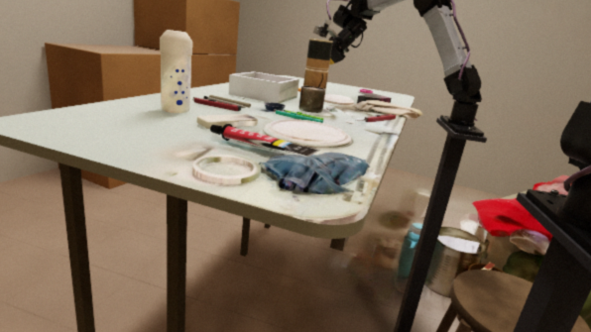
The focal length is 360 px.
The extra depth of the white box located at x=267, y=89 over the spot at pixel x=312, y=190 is 568 millimetres.
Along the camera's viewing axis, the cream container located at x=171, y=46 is 743 millimetres out.
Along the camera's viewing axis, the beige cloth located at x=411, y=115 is 1088 millimetres out.
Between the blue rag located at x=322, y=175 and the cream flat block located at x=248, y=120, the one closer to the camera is the blue rag.
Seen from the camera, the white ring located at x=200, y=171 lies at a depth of 476 millimetres.
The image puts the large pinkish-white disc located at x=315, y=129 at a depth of 776 millimetres.
